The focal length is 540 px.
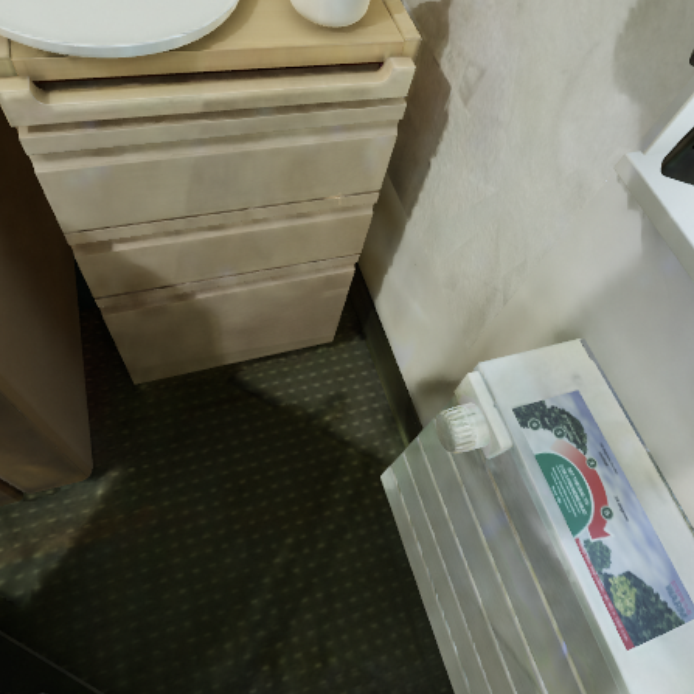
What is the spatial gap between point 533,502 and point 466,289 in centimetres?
34.6

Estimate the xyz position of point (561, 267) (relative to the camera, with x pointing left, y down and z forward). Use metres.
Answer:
(-0.225, -0.084, 0.563)

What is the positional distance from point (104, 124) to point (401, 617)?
2.915 feet

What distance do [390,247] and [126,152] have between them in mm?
533

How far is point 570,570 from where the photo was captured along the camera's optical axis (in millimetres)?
450

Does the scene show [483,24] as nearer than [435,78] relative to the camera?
Yes

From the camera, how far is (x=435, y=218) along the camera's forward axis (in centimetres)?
79.2

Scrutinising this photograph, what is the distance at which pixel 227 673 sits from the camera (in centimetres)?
89.4

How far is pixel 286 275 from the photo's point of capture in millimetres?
832

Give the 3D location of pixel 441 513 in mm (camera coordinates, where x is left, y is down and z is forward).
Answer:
(-119, 206, 685)

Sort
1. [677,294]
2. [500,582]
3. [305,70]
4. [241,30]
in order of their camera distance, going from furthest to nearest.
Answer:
1. [500,582]
2. [305,70]
3. [241,30]
4. [677,294]

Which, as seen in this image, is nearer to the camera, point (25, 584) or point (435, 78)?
point (435, 78)

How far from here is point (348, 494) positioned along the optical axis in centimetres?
104.8

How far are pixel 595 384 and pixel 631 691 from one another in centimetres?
25.1

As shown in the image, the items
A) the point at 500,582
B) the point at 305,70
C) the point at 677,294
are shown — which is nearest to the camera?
the point at 677,294

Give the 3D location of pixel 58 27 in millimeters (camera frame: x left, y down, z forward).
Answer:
(244, -272, 445)

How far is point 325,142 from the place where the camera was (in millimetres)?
596

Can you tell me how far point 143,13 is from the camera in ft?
1.55

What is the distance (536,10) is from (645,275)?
281mm

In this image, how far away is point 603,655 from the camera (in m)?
0.43

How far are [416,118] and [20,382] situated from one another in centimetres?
63.0

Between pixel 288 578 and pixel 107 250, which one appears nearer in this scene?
pixel 107 250

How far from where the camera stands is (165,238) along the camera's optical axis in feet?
2.19
